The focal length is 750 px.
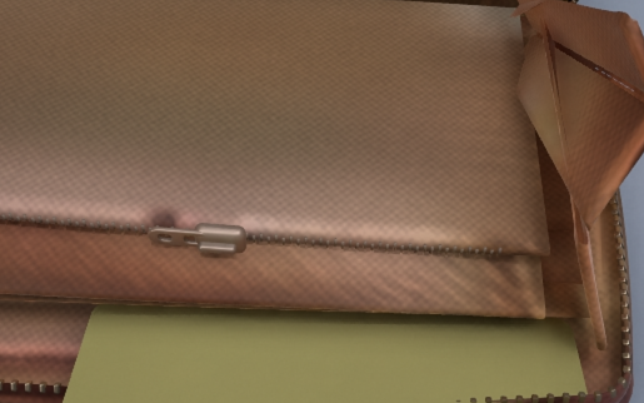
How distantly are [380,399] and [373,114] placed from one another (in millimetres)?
55

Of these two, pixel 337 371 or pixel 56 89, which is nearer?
pixel 337 371

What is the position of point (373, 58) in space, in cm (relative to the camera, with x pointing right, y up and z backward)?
(1.1, 3.0, -15.7)

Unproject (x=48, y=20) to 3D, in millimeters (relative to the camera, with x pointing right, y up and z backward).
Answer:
(-59, 39, -162)

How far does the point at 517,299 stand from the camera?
129 mm

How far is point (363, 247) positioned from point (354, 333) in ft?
0.050

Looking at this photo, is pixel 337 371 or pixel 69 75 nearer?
pixel 337 371

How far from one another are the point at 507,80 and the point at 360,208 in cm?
4.6

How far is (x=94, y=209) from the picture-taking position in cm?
13.1

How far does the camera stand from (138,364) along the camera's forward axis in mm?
127

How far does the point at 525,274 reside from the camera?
0.132m

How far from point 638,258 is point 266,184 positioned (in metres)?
0.075

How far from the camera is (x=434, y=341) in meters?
0.131

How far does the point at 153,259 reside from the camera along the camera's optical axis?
131mm

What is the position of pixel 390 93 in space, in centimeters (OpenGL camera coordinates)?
(1.4, 2.2, -15.1)

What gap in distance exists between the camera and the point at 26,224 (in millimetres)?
134

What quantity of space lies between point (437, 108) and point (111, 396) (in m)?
0.081

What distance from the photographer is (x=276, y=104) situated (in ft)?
0.485

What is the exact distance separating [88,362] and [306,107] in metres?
0.062

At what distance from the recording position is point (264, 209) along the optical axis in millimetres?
132

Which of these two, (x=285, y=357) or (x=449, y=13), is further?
(x=449, y=13)
